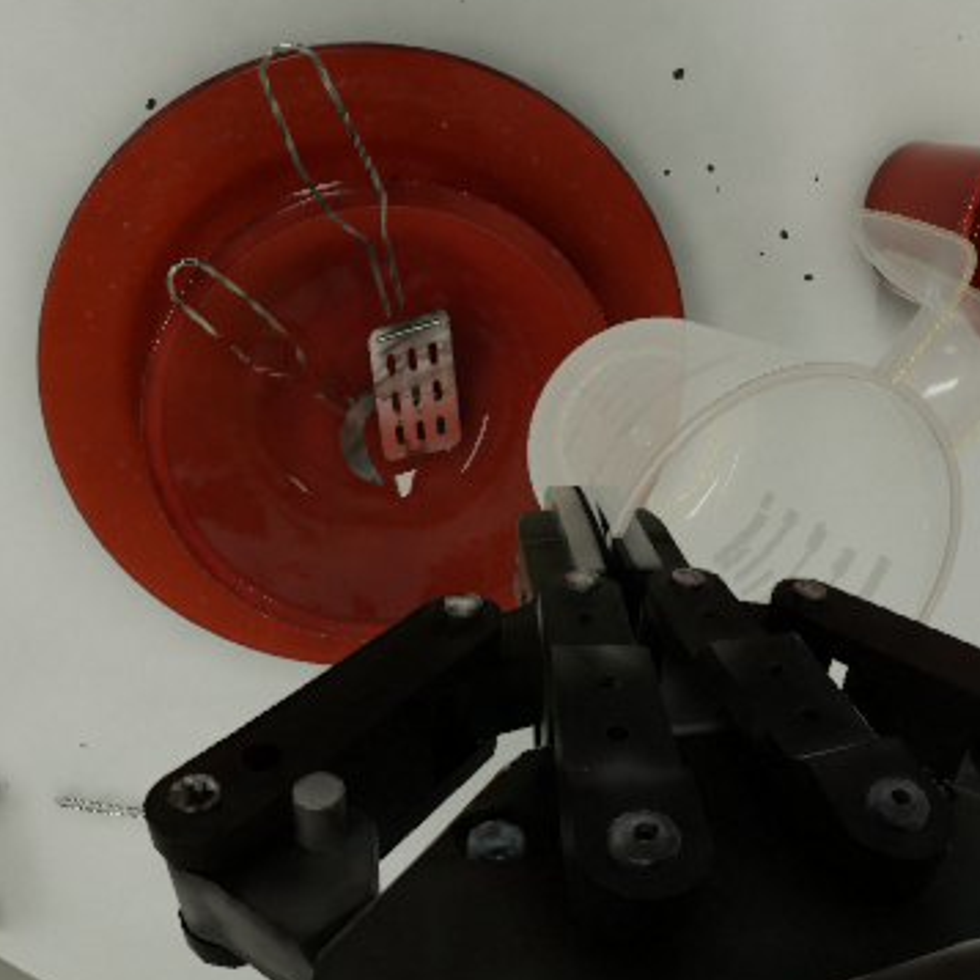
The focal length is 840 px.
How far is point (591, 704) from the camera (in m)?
0.089
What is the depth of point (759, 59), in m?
0.318
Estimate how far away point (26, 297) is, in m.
0.321
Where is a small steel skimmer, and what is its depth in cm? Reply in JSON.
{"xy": [355, 454], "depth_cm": 34.1}
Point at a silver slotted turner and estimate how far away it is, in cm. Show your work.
Location: (435, 333)
Opposite edges: (376, 390), (455, 380)
Apparent size = sqrt((455 - 376)**2 + (390 - 380)**2) = 80 px
True size ~ 3.0 cm
Distance from the camera = focal length * true size / apparent size = 840 * 3.0 / 80 = 31.5 cm
